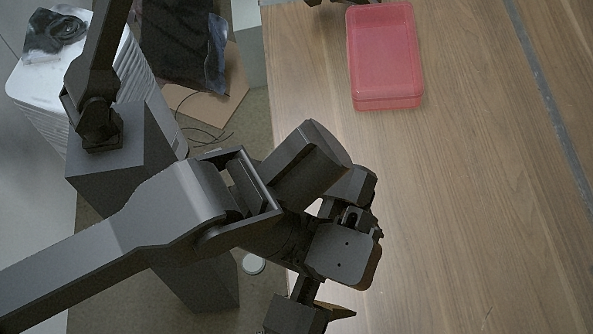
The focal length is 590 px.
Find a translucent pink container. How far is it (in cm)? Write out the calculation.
Position in the image: (377, 28)
Endpoints: (346, 60), (419, 53)
Size in the image = √((419 − 346)² + (60 − 53)²) = 73 px
Actual size ≈ 12.3 cm
Depth = focal length × actual size ÷ size in the image = 590 × 12.3 ÷ 73 = 99.4 cm
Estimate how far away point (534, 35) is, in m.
1.06
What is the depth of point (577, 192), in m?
0.91
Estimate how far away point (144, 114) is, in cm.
107.3
